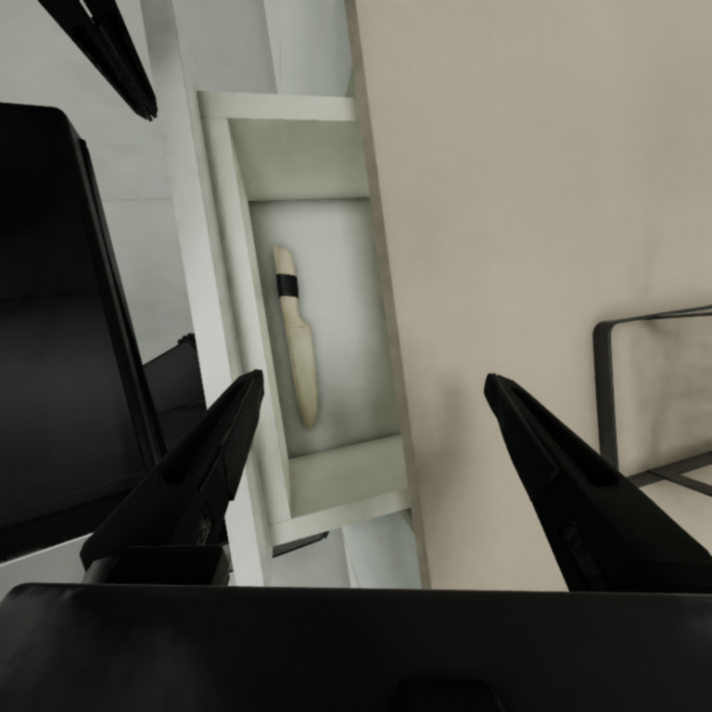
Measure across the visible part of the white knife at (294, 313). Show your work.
Real size ≈ 19.9 cm
Edge pixels: (283, 248), (315, 424)
Size in pixels = √((315 - 283)² + (424 - 248)²) = 179 px
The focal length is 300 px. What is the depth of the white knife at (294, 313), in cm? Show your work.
Distance from the camera = focal length · real size / size in pixels = 300 · 19.9 / 179 = 33.4 cm
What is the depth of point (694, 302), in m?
0.232
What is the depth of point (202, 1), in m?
0.857
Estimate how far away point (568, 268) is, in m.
0.203
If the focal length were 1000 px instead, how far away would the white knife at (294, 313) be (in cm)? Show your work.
Distance from the camera = focal length · real size / size in pixels = 1000 · 19.9 / 179 = 111.2 cm
